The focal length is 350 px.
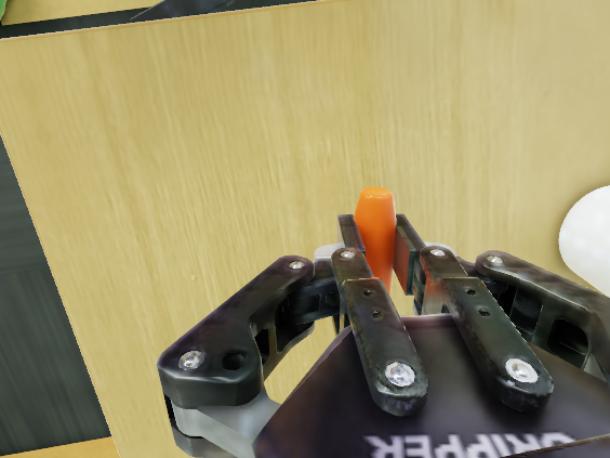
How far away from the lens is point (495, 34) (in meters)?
0.227

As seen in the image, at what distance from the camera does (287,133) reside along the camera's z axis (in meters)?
0.239

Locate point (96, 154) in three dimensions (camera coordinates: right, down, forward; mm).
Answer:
(-137, -50, 237)

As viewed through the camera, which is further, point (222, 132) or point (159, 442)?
point (159, 442)

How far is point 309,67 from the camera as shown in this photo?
22.8 cm

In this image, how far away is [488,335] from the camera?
0.265 feet

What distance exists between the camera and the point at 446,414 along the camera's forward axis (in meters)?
0.070

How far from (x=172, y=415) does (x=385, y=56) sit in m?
0.228

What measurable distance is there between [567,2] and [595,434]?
274 millimetres

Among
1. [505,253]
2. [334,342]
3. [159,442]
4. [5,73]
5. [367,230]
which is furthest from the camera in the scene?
[159,442]

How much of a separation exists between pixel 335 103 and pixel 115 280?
0.202 meters

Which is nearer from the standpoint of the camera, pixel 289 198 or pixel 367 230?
pixel 367 230

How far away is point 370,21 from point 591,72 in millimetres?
161

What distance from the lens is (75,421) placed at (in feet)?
3.900

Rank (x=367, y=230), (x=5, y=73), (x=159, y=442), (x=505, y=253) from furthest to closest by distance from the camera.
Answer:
(x=159, y=442), (x=5, y=73), (x=367, y=230), (x=505, y=253)

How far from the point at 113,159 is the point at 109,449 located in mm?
1374

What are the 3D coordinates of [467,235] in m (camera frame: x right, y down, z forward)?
(0.126, 0.005, 0.266)

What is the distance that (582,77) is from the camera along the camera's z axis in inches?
9.34

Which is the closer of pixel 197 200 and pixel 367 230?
pixel 367 230

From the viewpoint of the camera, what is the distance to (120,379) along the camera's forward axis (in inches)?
11.24

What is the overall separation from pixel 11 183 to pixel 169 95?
1.006 m

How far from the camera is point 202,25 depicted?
0.218 metres

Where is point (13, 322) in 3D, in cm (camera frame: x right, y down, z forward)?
(-85.8, 27.3, 107.6)
